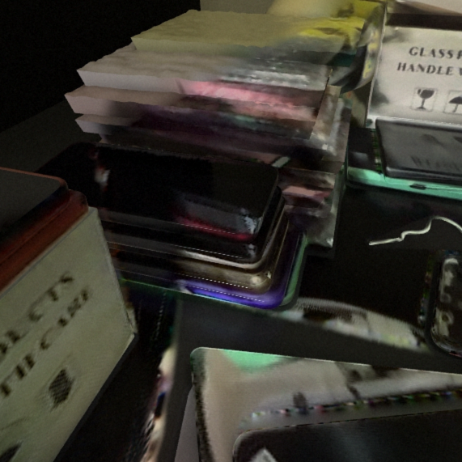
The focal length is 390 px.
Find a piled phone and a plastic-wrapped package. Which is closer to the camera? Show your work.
Piled phone: pixel (203, 192), depth ≈ 23.1 cm
Plastic-wrapped package: pixel (340, 49), depth ≈ 30.9 cm
Depths: 23.1 < 30.9
Closer: piled phone
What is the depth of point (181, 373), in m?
0.202
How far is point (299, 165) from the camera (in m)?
0.288
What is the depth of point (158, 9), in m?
0.662
